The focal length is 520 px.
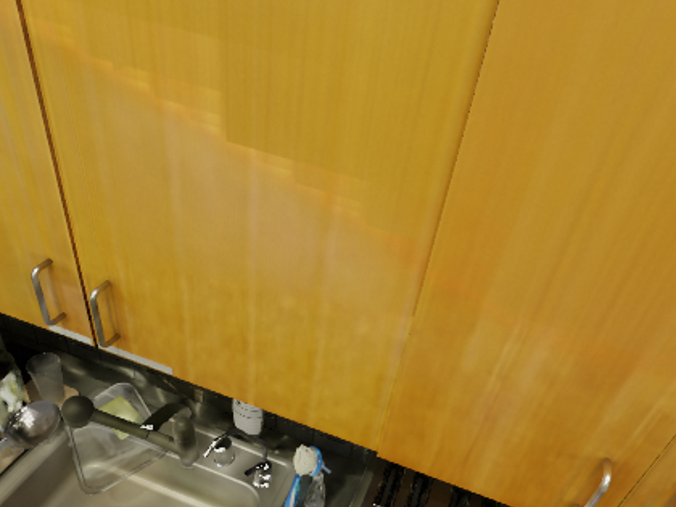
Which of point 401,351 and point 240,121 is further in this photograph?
point 401,351

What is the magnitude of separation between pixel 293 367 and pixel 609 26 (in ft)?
1.68

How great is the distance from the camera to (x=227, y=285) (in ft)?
2.15

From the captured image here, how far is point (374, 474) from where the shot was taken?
97.2cm

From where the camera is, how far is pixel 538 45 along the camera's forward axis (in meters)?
0.40

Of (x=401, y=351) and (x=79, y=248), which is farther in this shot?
(x=79, y=248)

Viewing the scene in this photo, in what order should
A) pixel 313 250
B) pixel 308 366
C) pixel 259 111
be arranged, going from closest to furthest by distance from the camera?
pixel 259 111 < pixel 313 250 < pixel 308 366

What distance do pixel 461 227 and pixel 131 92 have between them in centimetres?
36.3

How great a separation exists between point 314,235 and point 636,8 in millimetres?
347

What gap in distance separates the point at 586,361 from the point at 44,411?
3.676 feet

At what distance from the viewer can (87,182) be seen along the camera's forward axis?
2.145ft

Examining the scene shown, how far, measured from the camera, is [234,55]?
19.84 inches

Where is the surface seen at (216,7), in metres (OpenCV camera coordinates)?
(-0.105, -0.215, 0.488)

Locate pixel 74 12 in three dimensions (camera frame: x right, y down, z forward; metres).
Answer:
(-0.252, -0.230, 0.544)

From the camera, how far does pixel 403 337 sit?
597 mm

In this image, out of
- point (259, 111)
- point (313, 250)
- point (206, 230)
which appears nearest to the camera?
point (259, 111)

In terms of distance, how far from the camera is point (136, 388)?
135.1 cm

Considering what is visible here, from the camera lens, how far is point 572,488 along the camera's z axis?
609mm

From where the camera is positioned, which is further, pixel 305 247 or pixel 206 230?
pixel 206 230

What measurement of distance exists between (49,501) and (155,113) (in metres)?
1.06

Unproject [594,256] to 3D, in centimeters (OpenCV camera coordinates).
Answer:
(23.3, 0.4, 46.1)

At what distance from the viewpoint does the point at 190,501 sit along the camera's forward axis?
1.24m

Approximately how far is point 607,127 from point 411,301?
0.26 meters
